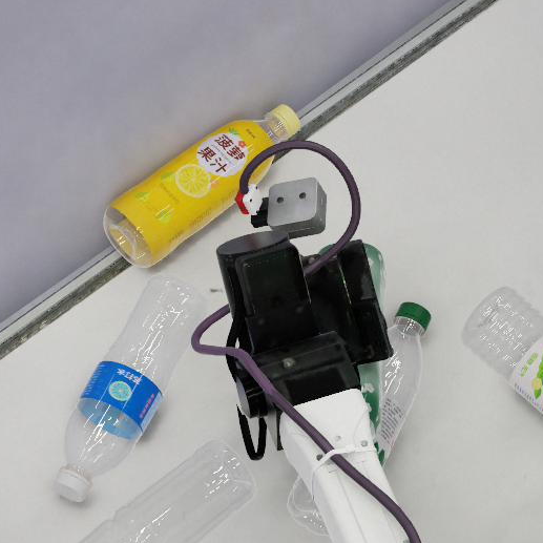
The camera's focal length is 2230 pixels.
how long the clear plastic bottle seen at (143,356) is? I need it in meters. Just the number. 0.20
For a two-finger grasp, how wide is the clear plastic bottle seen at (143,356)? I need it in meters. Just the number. 0.06
